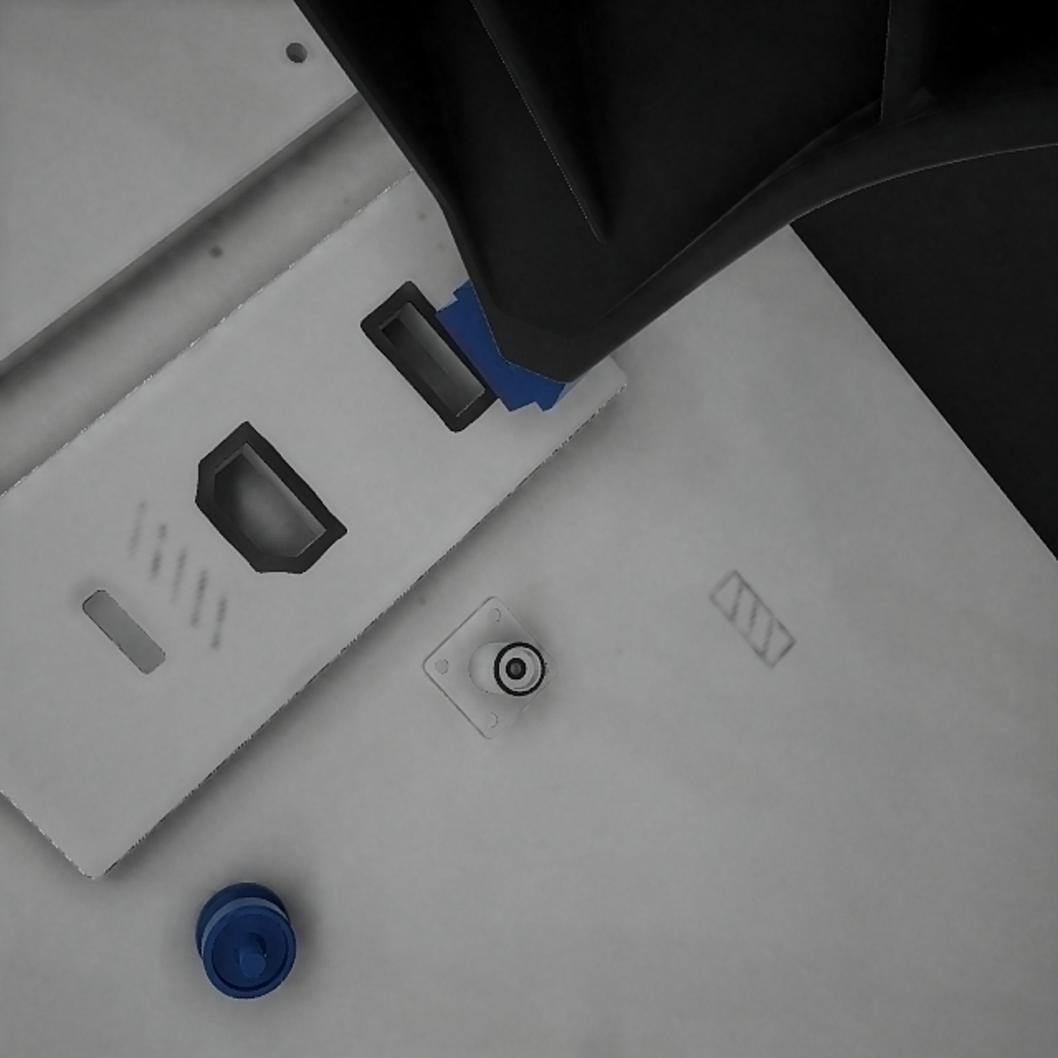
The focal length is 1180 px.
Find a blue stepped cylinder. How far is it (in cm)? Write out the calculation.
Location: (242, 948)
Opposite edges: (200, 956), (290, 925)
Apparent span = sqrt((290 - 200)^2 + (956 - 925)^2) = 95 px
Actual span ≈ 1.3 cm
Distance from the camera = focal length * actual span / apparent span = 1180 * 1.3 / 95 = 16.1 cm
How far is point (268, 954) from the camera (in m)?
0.171
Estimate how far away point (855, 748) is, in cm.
21.9
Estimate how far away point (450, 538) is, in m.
0.190
